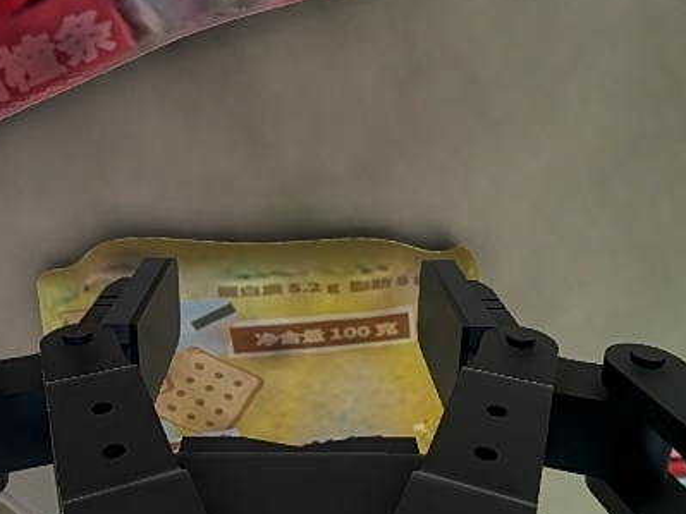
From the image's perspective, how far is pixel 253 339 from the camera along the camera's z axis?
21.0 cm

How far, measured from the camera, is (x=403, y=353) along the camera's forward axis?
21.7 centimetres

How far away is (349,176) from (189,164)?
52 mm

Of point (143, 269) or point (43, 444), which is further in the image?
point (143, 269)

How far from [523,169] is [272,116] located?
0.083 metres

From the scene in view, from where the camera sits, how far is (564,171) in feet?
0.694

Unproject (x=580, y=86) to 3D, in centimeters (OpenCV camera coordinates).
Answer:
(7.2, -5.2, 19.8)

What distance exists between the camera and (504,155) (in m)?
0.208

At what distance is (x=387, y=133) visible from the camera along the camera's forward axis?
201 mm

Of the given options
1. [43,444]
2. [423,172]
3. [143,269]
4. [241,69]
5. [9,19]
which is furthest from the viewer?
[423,172]

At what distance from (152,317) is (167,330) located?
0.016 m

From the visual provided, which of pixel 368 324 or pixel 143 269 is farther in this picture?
pixel 368 324

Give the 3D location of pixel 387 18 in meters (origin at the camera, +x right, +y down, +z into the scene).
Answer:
(0.013, -0.070, 0.183)

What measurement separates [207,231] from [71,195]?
0.150 ft

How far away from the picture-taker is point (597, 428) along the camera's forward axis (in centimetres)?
10.6

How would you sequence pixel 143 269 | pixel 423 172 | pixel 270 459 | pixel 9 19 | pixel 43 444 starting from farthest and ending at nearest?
1. pixel 423 172
2. pixel 9 19
3. pixel 143 269
4. pixel 43 444
5. pixel 270 459

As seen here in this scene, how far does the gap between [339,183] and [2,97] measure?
10.4 centimetres

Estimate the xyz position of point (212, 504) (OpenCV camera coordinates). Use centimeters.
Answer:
(-1.5, 2.8, 7.4)

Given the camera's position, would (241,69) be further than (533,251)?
No

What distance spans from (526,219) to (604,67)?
0.053m

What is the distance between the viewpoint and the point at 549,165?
210mm

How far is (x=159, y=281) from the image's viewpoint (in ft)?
0.432

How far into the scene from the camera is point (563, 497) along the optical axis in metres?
0.289
